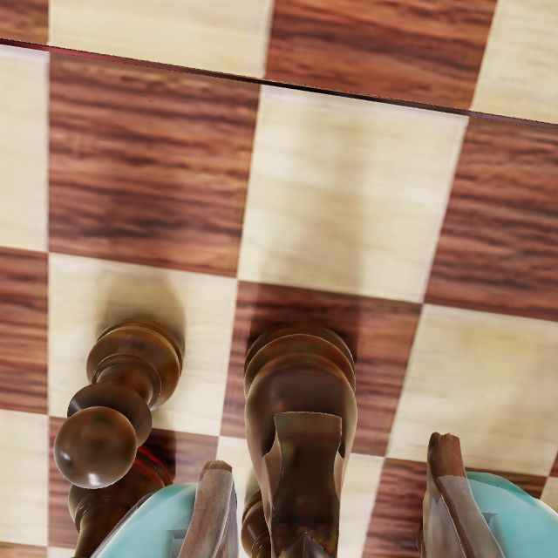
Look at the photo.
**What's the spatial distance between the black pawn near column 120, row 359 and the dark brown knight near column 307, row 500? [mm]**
36 mm.

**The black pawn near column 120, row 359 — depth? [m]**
0.09 m.

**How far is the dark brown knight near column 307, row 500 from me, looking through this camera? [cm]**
7 cm.

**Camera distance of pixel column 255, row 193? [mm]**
88 mm.

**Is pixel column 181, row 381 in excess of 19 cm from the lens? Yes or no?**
No.

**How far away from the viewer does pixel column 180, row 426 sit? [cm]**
10 cm.

